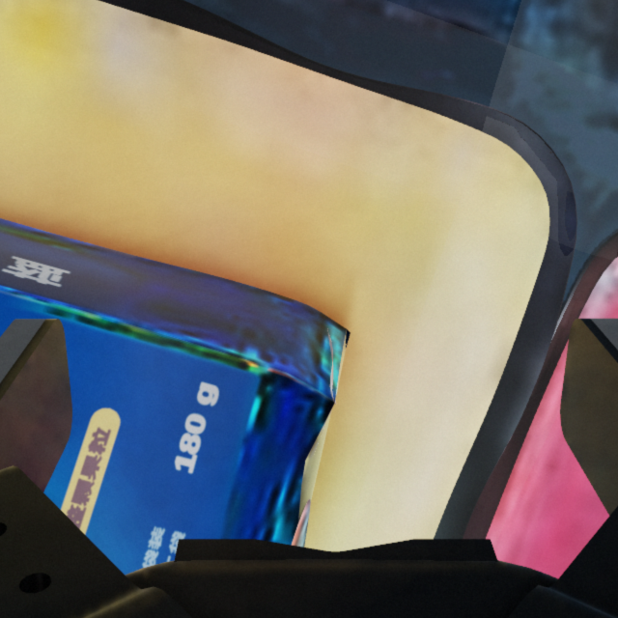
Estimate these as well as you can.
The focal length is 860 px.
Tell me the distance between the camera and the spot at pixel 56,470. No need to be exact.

23 cm

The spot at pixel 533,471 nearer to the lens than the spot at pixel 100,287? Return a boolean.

false

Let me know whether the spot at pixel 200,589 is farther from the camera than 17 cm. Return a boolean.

false

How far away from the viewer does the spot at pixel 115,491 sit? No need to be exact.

23 cm

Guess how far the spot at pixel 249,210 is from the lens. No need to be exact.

26 cm

